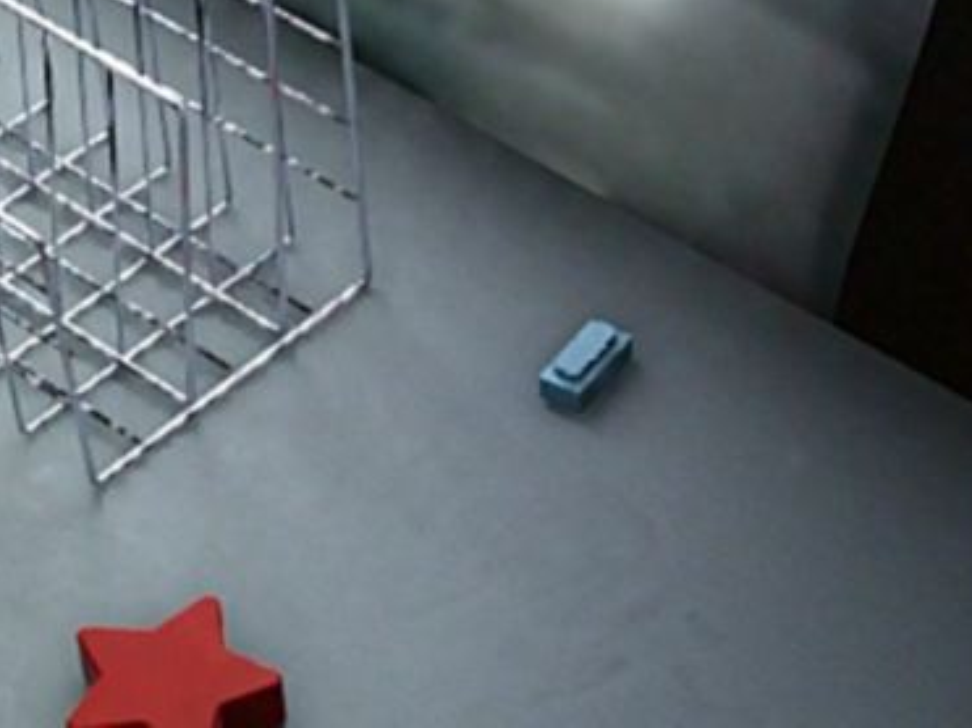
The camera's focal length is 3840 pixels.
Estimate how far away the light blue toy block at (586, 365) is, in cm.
121.3
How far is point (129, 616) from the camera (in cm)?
111.6
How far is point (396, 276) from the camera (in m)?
1.223
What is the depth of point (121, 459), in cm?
116.7
